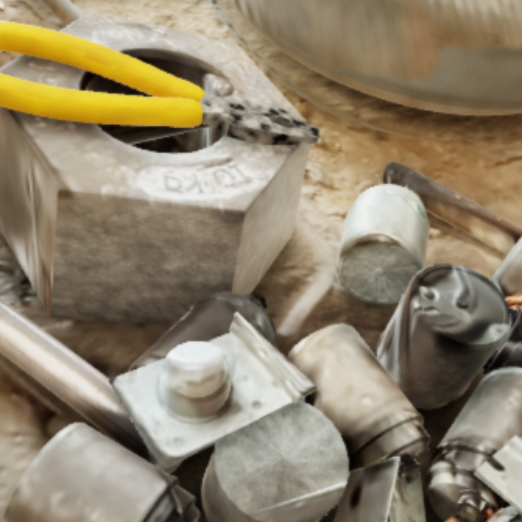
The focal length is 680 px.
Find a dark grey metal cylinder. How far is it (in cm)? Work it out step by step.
Pixel: (424, 356)
Edges: (398, 304), (483, 366)
Span in pixels = √((483 - 398)² + (366 - 304)²) = 105 px
True span ≈ 5.5 cm
Depth = focal length × true span / span in pixels = 680 × 5.5 / 105 = 35.6 cm
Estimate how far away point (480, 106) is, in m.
0.54
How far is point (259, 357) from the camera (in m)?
0.32
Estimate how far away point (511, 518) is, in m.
0.28
